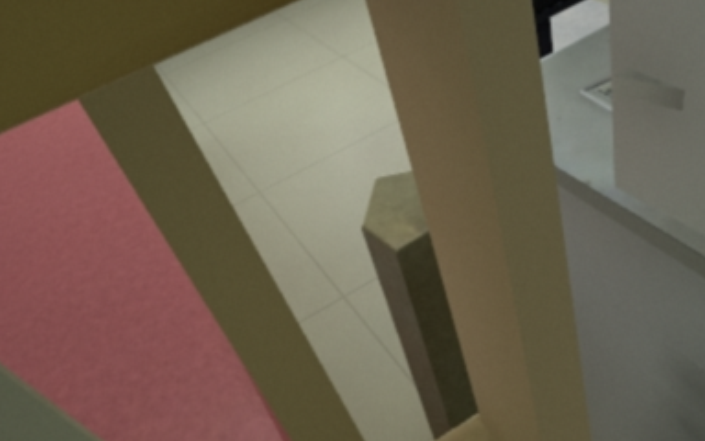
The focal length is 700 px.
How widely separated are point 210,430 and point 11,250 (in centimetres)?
72.5

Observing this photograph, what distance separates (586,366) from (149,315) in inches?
27.03

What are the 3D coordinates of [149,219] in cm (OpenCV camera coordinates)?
(-39.1, -0.1, 138.1)

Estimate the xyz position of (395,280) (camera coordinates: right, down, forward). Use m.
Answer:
(0.060, 0.083, 0.966)

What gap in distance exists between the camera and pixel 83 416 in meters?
1.017

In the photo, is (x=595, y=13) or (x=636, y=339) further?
(x=595, y=13)

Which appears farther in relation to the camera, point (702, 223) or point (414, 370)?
point (414, 370)

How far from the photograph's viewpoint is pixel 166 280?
1.213m

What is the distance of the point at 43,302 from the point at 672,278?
41.62 inches

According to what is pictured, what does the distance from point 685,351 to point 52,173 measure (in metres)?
1.427

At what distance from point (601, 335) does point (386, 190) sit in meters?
0.372

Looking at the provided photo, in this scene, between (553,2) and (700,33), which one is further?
(553,2)

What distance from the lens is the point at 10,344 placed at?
3.912 ft

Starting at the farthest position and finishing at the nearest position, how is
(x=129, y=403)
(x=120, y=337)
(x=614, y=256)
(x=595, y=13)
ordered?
(x=595, y=13) → (x=120, y=337) → (x=129, y=403) → (x=614, y=256)

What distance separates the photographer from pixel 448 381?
1081mm

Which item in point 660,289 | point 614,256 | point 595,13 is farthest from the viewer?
point 595,13

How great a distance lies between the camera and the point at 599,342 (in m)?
0.798

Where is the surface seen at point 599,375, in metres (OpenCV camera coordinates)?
(0.303, 0.190, 0.841)

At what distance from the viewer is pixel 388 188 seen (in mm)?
1018

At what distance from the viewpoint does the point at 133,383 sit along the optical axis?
104.1 centimetres

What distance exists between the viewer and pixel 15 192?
1.618 meters

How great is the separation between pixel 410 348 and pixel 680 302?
0.528 m

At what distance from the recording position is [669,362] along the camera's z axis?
2.234ft
